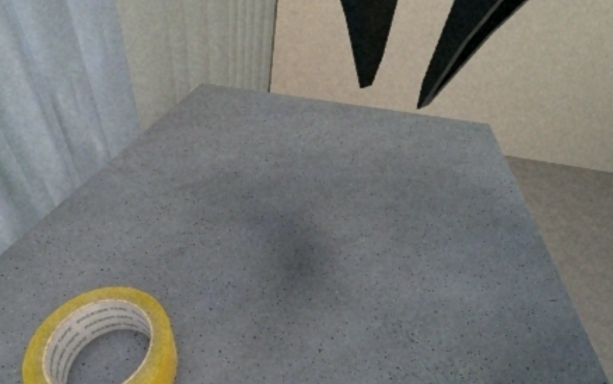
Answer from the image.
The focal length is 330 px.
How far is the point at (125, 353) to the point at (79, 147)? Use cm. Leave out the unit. 33.7
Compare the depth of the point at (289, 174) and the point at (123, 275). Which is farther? point at (289, 174)
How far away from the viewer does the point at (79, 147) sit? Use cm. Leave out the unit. 43.6
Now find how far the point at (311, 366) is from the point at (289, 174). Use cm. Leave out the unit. 29.5
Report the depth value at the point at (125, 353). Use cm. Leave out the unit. 24.4
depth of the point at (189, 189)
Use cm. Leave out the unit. 44.3
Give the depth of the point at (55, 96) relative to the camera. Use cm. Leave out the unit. 38.5
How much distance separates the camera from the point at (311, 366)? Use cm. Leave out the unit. 27.6
